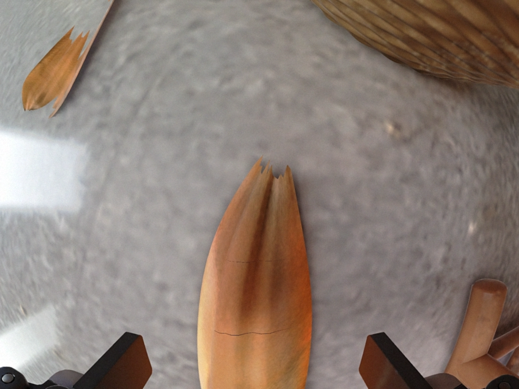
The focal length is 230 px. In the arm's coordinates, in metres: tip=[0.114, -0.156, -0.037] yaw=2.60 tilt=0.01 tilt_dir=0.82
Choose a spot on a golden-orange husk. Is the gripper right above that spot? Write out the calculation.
Golden-orange husk: pixel (269, 286)
Where the gripper would land: (256, 306)
Gap right in the picture ≈ 0.008 m
Gap up in the picture ≈ 0.013 m
Picture right, in the arm's axes = (cos(yaw), sin(yaw)) = (cos(2.60), sin(2.60)) = (-0.857, 0.516)
Picture up, in the arm's axes = (-sin(yaw), cos(yaw)) = (-0.516, -0.857)
Move = gap right × picture right + gap up × picture up = 0.008 × (-0.857, 0.516) + 0.013 × (-0.516, -0.857) = (-0.014, -0.007) m
Goal = tip + move = (0.114, -0.156) + (-0.014, -0.007) = (0.100, -0.163) m
Length of the move = √((-0.014)² + (-0.007)²) = 0.016 m
Lined up (within 0.02 m)? 0.016 < 0.02, so yes
